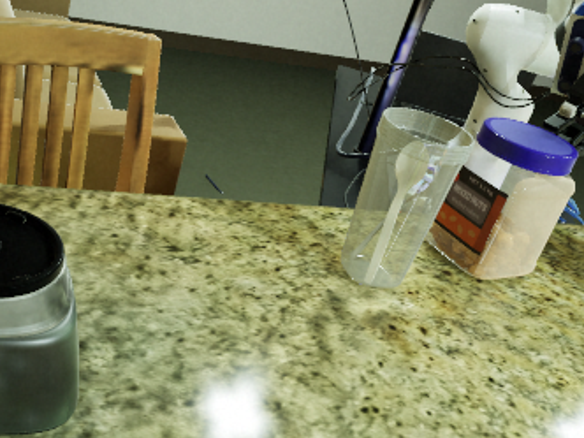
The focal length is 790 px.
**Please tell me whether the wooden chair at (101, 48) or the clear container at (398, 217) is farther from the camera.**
The wooden chair

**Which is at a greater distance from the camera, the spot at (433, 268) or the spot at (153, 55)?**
The spot at (153, 55)

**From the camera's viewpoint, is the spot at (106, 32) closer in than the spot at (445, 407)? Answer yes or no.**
No

